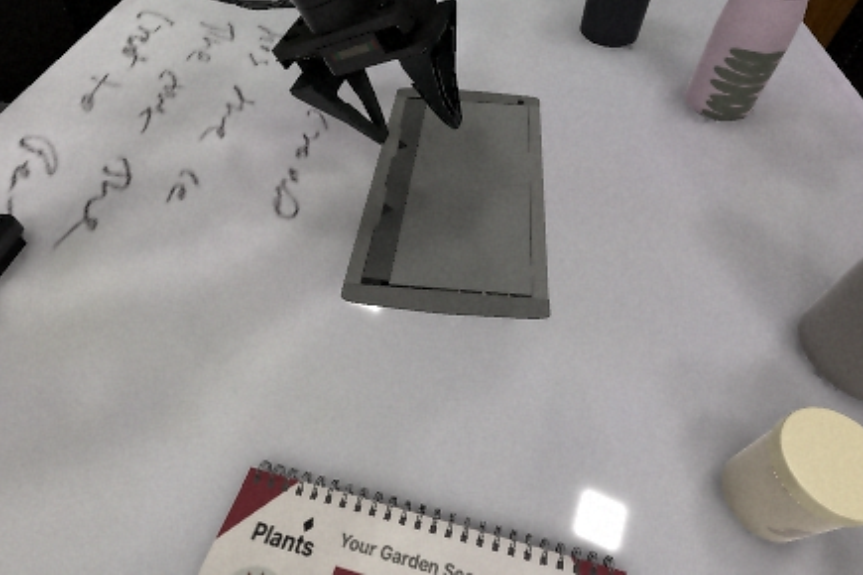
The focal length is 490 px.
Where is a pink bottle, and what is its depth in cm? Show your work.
Pixel: (750, 28)
Opposite edges: (710, 33), (777, 67)
Apparent span = √((777 - 710)² + (67 - 33)²) = 75 px
True span ≈ 7.0 cm
Depth = focal length × true span / apparent span = 490 × 7.0 / 75 = 45.7 cm
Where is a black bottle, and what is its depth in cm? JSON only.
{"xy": [619, 2], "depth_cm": 55.7}
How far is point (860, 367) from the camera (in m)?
0.307
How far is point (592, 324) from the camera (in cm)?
35.5
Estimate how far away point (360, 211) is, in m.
0.417
